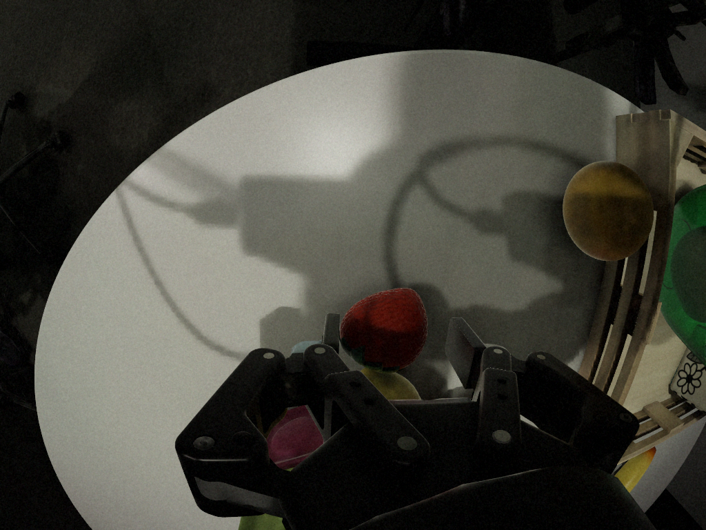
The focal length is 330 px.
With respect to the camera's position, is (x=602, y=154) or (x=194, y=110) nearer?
(x=602, y=154)

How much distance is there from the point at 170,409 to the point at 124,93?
1.046 m

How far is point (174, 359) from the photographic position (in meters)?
0.195

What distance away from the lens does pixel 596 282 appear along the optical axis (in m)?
0.201

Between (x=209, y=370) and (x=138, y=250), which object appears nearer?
(x=138, y=250)

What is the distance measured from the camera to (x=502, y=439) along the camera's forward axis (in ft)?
0.225

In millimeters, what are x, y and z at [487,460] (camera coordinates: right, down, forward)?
(33, 48, 68)

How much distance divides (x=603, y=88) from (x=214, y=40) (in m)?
0.994

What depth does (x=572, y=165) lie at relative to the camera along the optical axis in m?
0.180

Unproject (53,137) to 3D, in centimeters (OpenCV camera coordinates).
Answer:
(-100.5, -42.7, 72.7)

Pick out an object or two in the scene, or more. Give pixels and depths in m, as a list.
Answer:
- small red fruit [387,340]: 0.153 m

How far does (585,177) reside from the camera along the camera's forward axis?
0.152 meters

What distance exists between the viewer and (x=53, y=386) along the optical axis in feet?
0.647

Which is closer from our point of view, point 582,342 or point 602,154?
point 602,154

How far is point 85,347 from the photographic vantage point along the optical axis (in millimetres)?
190

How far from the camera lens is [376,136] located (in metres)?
0.171

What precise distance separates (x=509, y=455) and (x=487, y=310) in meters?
0.143

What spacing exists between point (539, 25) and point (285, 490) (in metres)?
1.288
